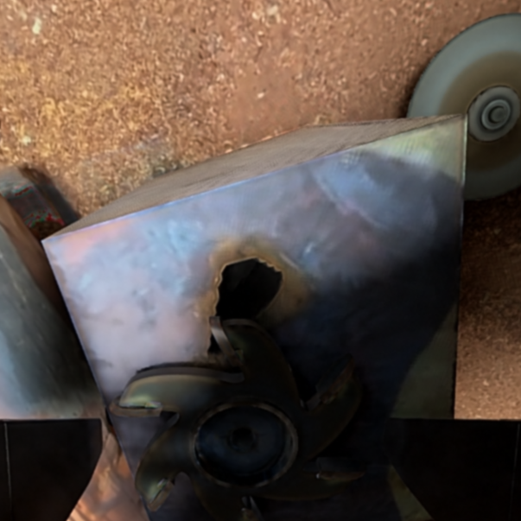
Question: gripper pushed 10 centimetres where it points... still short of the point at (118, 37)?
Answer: Yes

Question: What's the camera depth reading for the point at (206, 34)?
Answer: 29.1 centimetres

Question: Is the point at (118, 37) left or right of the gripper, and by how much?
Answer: 7.0 centimetres left

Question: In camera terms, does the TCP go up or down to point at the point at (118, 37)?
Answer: Up

